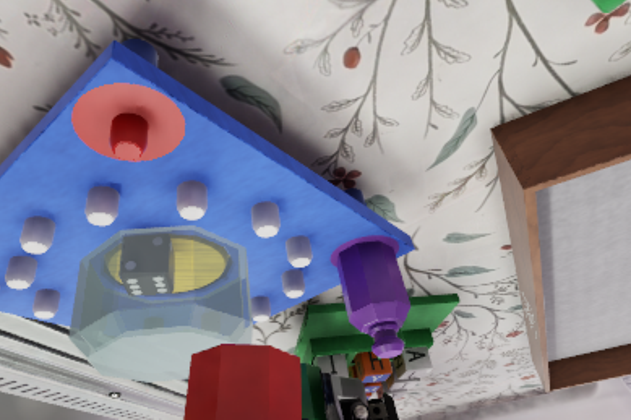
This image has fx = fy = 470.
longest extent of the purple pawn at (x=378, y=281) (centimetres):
4.2
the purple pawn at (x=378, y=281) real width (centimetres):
2.3
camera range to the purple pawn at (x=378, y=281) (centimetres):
17.2
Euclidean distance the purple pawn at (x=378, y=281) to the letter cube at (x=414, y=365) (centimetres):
18.9
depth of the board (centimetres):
15.4
